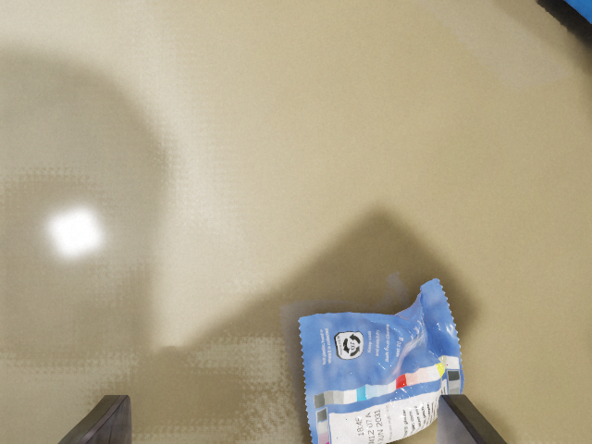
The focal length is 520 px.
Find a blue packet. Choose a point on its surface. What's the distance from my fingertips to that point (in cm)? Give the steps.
Where the fingertips would meet: pixel (286, 410), depth ≈ 15.9 cm
Blue packet: pixel (348, 377), depth ≈ 21.7 cm
Forward = object depth - fingertip depth = 21.7 - 15.9 = 5.8 cm
Right of the fingertips ≈ 2.5 cm
Down from the fingertips ≈ 0.8 cm
Total distance = sqrt(forward^2 + right^2 + down^2) = sqrt(5.8^2 + 2.5^2 + 0.8^2) = 6.4 cm
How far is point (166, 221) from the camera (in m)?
0.217
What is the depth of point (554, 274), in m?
0.261
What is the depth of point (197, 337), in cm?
21.9
